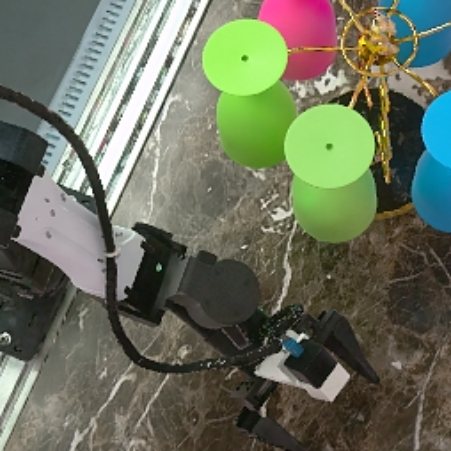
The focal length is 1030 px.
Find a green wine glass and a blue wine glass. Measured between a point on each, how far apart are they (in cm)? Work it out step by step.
Green wine glass: pixel (256, 71), depth ≈ 89.5 cm
Blue wine glass: pixel (448, 196), depth ≈ 92.1 cm
Gap in the image plane ≈ 20.5 cm
Depth gap = 92.1 - 89.5 = 2.6 cm
Straight-line distance = √(gap in the image plane² + depth gap²) = √(20.5² + 2.6²) = 20.7 cm
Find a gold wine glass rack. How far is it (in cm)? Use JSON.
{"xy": [400, 146], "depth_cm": 115.0}
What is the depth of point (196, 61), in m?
1.250
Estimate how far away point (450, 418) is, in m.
1.063
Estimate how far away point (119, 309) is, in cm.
95.3
